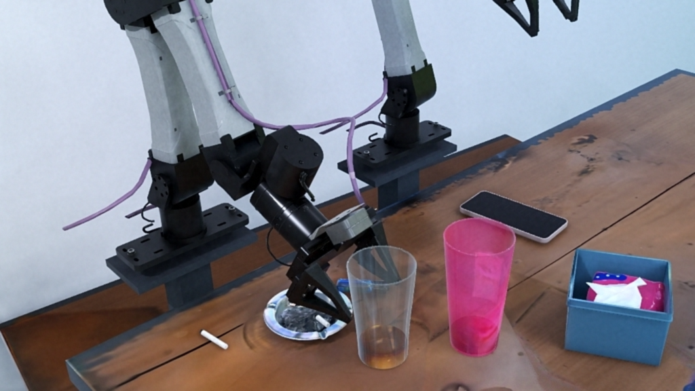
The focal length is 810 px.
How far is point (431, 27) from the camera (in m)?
2.153
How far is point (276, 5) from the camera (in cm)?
180.0
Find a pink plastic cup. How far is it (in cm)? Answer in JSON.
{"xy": [474, 258], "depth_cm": 93.9}
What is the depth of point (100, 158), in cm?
164.6
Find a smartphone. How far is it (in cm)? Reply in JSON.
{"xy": [538, 231], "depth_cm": 125.7}
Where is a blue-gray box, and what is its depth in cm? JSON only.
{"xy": [584, 324], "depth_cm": 99.9}
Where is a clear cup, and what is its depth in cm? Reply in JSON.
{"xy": [382, 318], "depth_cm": 96.1}
